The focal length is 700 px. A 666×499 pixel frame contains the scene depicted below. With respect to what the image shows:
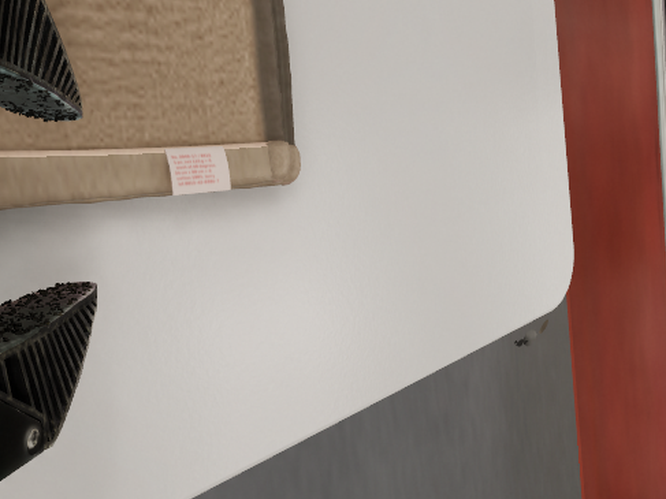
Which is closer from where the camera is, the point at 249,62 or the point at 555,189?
the point at 249,62

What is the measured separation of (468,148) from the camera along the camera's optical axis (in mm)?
408

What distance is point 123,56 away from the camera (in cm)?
24.7

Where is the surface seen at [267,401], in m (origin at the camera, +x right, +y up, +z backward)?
(-0.029, -0.067, -0.307)

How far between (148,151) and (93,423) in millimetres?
100

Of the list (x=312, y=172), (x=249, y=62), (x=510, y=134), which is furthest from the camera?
(x=510, y=134)

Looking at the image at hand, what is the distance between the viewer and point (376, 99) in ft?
1.156

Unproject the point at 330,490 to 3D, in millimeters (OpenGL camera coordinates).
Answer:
(-6, -499, -1447)

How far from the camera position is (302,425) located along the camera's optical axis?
1.057ft

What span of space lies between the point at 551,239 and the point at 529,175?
51 mm

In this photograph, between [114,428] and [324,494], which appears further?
[324,494]

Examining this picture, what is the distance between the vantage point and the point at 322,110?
32.6cm

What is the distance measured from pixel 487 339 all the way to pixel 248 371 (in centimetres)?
18.2

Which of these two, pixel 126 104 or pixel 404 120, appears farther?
pixel 404 120

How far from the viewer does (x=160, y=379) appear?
27.0 cm

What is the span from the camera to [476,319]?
1.368ft

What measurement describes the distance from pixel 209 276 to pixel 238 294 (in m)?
0.017

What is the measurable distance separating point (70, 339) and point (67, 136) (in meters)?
0.089

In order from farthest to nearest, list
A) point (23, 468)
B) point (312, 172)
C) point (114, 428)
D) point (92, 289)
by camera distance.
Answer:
point (312, 172), point (114, 428), point (23, 468), point (92, 289)

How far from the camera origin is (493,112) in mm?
425

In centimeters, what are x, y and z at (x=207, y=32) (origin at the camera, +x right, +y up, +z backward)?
(-4.9, 8.5, -27.2)

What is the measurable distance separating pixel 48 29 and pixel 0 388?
0.086 meters

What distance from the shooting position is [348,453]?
58.38 inches
